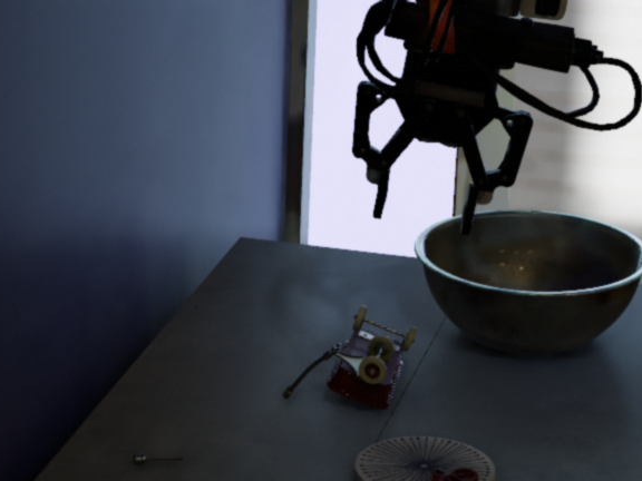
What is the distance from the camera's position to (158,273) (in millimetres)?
2092

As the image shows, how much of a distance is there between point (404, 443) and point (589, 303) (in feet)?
0.740

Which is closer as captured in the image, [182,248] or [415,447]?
[415,447]

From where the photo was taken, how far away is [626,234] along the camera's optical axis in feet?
6.754

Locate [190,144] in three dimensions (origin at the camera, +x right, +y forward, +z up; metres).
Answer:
(-0.116, 2.147, 0.085)

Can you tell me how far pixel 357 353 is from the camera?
192.1 centimetres

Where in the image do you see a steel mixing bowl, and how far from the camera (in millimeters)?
[501, 275], 2103 millimeters

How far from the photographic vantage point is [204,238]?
223.8cm

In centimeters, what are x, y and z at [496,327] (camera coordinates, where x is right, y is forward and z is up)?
(14.2, 196.2, -7.1)

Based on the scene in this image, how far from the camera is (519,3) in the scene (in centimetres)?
188.1

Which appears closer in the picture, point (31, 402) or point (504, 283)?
point (31, 402)

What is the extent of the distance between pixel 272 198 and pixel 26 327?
30.79 inches

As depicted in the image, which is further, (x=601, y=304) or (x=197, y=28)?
(x=197, y=28)

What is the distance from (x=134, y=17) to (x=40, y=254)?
258mm

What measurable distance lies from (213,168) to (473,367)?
0.387 m

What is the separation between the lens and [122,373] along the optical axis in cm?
201.2

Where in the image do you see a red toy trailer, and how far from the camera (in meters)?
[371, 379], 1.868 meters

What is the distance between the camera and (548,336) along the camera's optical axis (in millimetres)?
1961

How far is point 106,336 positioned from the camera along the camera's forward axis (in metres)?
1.954
